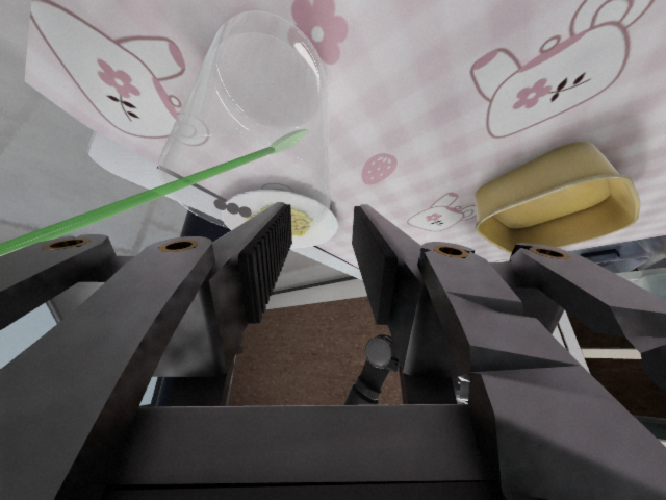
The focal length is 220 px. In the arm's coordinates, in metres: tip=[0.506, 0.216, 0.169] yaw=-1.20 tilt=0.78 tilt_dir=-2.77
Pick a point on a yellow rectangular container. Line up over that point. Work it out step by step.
Yellow rectangular container: at (528, 195)
Going straight down, the gripper lands at: (325, 108)
Offset right in the picture ≈ 0.192 m
Offset up in the picture ≈ -0.065 m
Picture right, in the arm's axes = (cos(yaw), sin(yaw)) = (cos(-1.20), sin(-1.20)) = (0.362, -0.932)
Picture up, in the arm's axes = (-sin(yaw), cos(yaw)) = (0.932, 0.362)
Move = offset right * picture right + offset up * picture up = 0.192 * (0.362, -0.932) + (-0.065) * (0.932, 0.362) = (0.009, -0.202) m
Goal = tip + move = (0.506, 0.216) + (0.009, -0.202) = (0.515, 0.014) m
Length of the move = sqrt(0.009^2 + (-0.202)^2) = 0.202 m
Lined up to begin with (within 0.02 m)? 0.202 >= 0.02, so no
